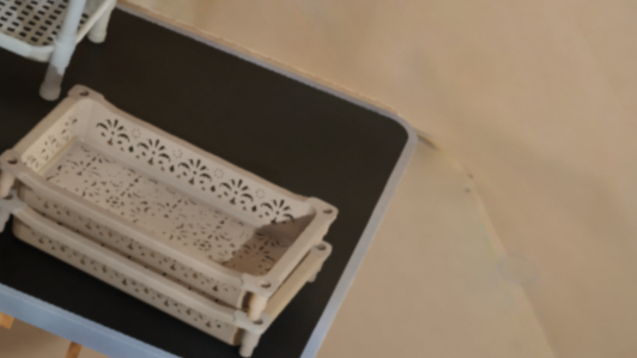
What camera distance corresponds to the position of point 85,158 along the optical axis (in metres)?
3.48

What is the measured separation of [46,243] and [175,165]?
0.18m

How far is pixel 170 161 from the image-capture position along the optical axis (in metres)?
3.48

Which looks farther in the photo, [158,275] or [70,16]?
[70,16]

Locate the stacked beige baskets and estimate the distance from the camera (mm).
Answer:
(314, 228), 3410 mm

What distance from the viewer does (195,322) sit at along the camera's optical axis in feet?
11.02

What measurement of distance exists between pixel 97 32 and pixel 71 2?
0.19m

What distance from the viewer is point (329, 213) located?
344.0cm

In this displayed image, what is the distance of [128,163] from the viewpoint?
349.8 centimetres

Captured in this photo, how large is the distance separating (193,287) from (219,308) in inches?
4.04

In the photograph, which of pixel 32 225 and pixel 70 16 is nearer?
pixel 32 225

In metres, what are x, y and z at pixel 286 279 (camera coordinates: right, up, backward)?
(-0.034, -0.108, -3.483)

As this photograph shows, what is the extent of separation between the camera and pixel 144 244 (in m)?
3.32

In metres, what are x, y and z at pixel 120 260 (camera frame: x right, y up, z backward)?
(-0.204, -0.084, -3.345)

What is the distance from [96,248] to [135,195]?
0.579 feet

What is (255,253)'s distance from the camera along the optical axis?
3433 mm

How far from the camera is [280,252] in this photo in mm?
3446
